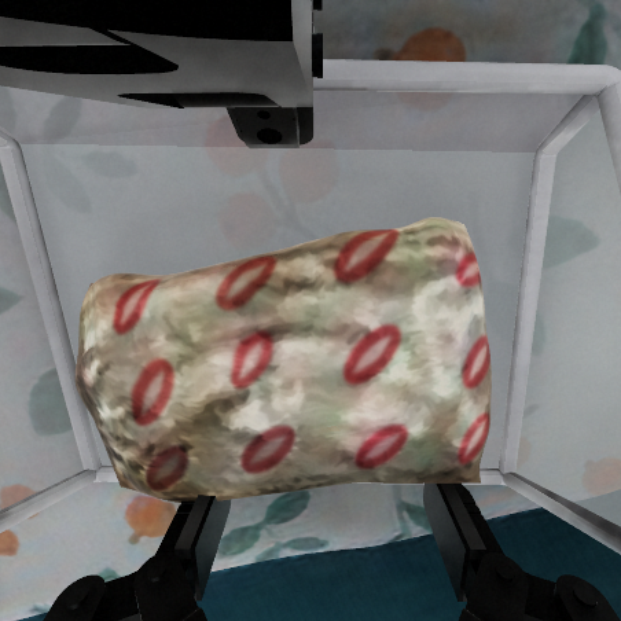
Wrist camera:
What is the direct line distance between the pale gold package at pixel 246,386 and pixel 199,448? Answer in centimetres. Round it. Return JSON.
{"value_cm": 3}

what is distance of pixel 412,467 to the camera
Answer in centimetres. Round it. Return JSON.
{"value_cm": 11}

what depth is the pale gold package at pixel 246,386 at
Answer in centimetres. Round it. Return JSON.
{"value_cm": 11}

Does the gap between the lens and pixel 455,542 exceed 5 cm? Return JSON.
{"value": true}

Could you estimate how much farther pixel 278,536 is from the camera than pixel 357,87? Answer in centimetres. Round it. Return JSON.
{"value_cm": 8}

Looking at this photo, what's the depth of pixel 301,462? Answer in centimetres. Round it. Return JSON.
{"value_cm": 11}

In this photo, does pixel 136,563 lie less than 10 cm from the point the shot was taken from? Return JSON.
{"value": false}

How far is pixel 199,448 from where the picture was taken? Answer in centimetres. Round it. Return JSON.
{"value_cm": 11}

